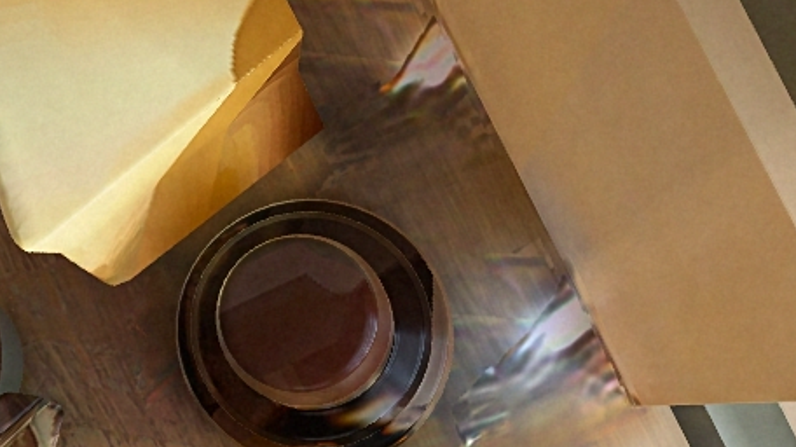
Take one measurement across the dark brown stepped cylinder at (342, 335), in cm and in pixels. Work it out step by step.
Actual size ≈ 13.4 cm
Endpoints: (176, 335), (453, 335)
Size in pixels = 453 - 176 = 277 px
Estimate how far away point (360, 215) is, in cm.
48.1
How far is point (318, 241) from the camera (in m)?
0.375
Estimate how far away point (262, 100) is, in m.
0.427
